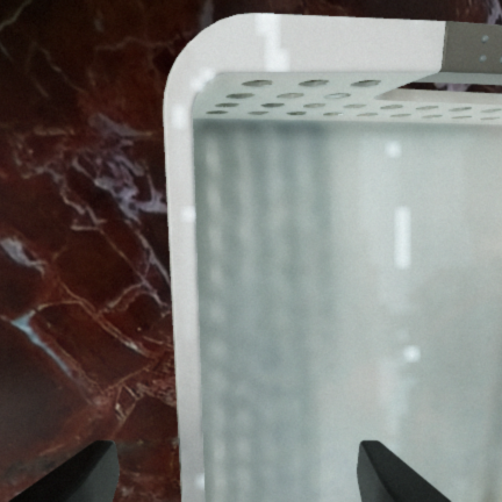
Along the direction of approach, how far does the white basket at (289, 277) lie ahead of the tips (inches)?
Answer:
Still 4.1 in.
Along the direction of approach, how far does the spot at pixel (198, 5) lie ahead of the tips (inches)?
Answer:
Still 4.3 in.
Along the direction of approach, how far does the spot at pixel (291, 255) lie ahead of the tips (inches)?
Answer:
Still 4.1 in.
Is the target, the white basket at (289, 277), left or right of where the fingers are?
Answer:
Right, I think.
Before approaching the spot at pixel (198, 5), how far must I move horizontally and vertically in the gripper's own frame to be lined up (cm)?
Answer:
Move 1.8 cm to the left and 10.3 cm up.
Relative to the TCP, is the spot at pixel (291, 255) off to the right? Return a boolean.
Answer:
true
